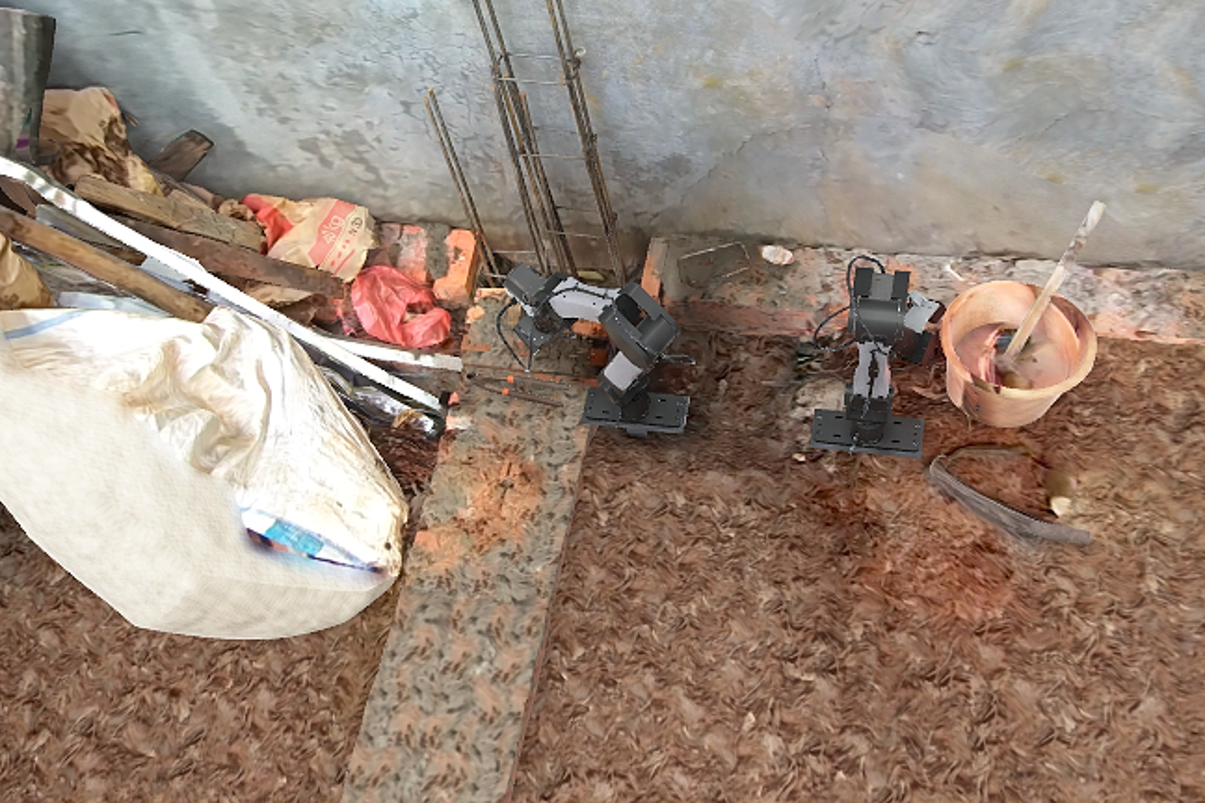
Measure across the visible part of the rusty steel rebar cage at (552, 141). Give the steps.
Physical size ≈ 15.5 cm
Edge pixels: (517, 151), (592, 130)
Apparent size = sqrt((592 - 517)^2 + (151 - 130)^2) = 78 px
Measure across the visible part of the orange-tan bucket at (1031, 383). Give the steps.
Physical size ≈ 26.8 cm
Edge pixels: (944, 354), (1095, 354)
Apparent size = 1095 - 944 = 151 px
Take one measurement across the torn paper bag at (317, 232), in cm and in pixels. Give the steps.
Physical size ≈ 28.3 cm
Edge pixels: (251, 210), (368, 249)
Apparent size = sqrt((368 - 251)^2 + (249 - 210)^2) = 123 px
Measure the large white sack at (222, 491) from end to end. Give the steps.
Physical size ≈ 81.8 cm
Edge pixels: (19, 310), (358, 612)
Apparent size = sqrt((358 - 19)^2 + (612 - 310)^2) = 454 px
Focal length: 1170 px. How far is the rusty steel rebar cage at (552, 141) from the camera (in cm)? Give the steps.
Depth = focal length * physical size / apparent size = 1170 * 15.5 / 78 = 232.5 cm
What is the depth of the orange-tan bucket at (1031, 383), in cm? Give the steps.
Depth = focal length * physical size / apparent size = 1170 * 26.8 / 151 = 207.7 cm
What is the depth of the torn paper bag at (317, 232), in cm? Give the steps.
Depth = focal length * physical size / apparent size = 1170 * 28.3 / 123 = 269.2 cm
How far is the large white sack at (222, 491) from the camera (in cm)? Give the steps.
Depth = focal length * physical size / apparent size = 1170 * 81.8 / 454 = 210.8 cm
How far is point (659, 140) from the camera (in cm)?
231.2
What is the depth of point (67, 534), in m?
2.03
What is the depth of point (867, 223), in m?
2.42
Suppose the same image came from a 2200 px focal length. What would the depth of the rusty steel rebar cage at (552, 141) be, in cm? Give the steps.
Depth = focal length * physical size / apparent size = 2200 * 15.5 / 78 = 437.2 cm
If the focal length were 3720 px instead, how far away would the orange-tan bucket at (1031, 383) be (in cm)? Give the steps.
Depth = focal length * physical size / apparent size = 3720 * 26.8 / 151 = 660.2 cm
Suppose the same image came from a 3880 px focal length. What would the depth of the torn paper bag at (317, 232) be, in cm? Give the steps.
Depth = focal length * physical size / apparent size = 3880 * 28.3 / 123 = 892.7 cm
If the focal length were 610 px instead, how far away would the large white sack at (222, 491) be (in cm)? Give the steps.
Depth = focal length * physical size / apparent size = 610 * 81.8 / 454 = 109.9 cm
